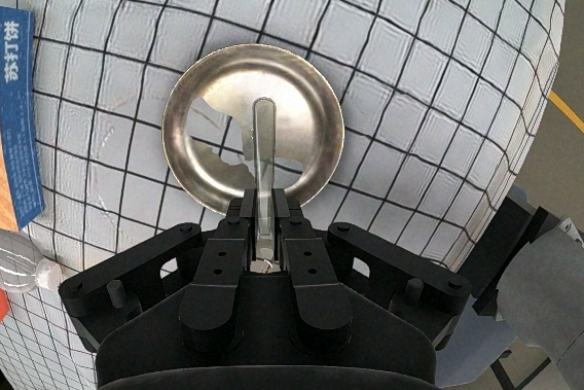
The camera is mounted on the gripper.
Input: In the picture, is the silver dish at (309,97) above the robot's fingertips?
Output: yes
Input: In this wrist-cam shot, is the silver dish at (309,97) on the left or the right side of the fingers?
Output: right
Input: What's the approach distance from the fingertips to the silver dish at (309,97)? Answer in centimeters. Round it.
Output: 9
